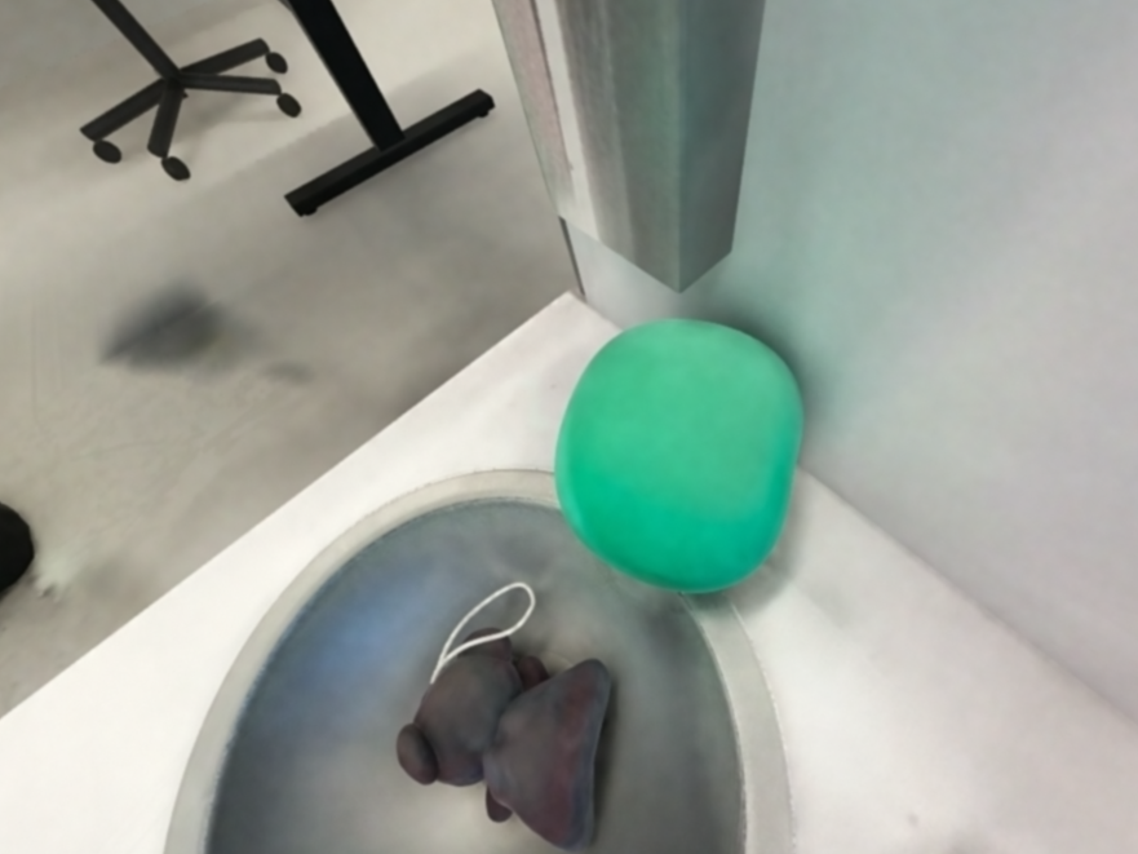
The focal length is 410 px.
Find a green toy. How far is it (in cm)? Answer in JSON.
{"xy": [637, 459], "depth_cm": 8.0}
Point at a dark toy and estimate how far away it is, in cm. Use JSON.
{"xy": [549, 751], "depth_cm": 11.9}
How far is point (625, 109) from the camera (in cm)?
6.5
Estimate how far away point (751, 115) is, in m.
0.07
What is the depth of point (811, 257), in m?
0.08
